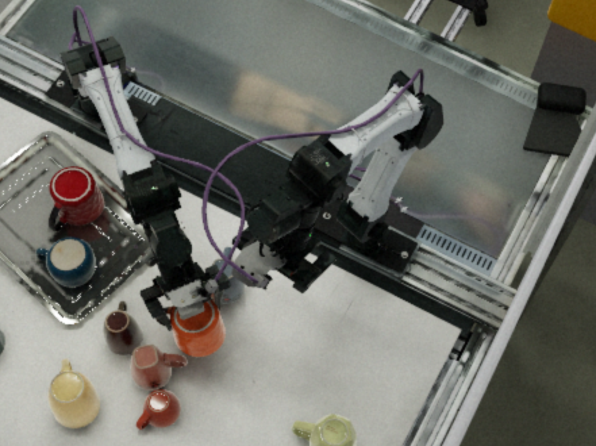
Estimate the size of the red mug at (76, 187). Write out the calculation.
True size ~ 11.6 cm
Opposite edges: (76, 166), (76, 225)
Size in the image = 225 - 166 = 59 px
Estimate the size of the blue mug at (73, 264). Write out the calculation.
True size ~ 9.0 cm
Opposite edges: (56, 242), (86, 281)
Size in the image = sqrt((86 - 56)**2 + (281 - 242)**2) = 49 px
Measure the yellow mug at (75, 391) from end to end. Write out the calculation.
True size ~ 8.2 cm
Opposite edges: (54, 413), (89, 378)
Size in the image = sqrt((89 - 54)**2 + (413 - 378)**2) = 49 px
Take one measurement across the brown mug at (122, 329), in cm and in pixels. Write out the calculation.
True size ~ 6.4 cm
Opposite edges: (105, 340), (136, 321)
Size in the image = sqrt((136 - 105)**2 + (340 - 321)**2) = 36 px
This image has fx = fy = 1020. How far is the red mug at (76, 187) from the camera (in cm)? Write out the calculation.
Distance = focal length * true size / size in the image = 1020 * 11.6 / 59 = 200.5 cm
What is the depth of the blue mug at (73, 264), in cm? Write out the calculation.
Distance = focal length * true size / size in the image = 1020 * 9.0 / 49 = 187.3 cm
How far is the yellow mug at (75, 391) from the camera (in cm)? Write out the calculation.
Distance = focal length * true size / size in the image = 1020 * 8.2 / 49 = 170.7 cm
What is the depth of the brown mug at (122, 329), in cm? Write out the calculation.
Distance = focal length * true size / size in the image = 1020 * 6.4 / 36 = 181.3 cm
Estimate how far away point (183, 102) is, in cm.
209.8
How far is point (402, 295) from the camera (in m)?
1.991
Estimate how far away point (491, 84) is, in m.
2.200
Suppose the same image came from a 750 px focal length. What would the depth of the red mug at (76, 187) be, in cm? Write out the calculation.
Distance = focal length * true size / size in the image = 750 * 11.6 / 59 = 147.5 cm
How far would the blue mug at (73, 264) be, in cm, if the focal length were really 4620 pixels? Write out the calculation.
Distance = focal length * true size / size in the image = 4620 * 9.0 / 49 = 848.6 cm
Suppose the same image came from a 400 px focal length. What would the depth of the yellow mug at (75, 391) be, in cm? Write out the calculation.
Distance = focal length * true size / size in the image = 400 * 8.2 / 49 = 66.9 cm
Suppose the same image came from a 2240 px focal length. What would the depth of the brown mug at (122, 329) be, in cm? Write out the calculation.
Distance = focal length * true size / size in the image = 2240 * 6.4 / 36 = 398.2 cm
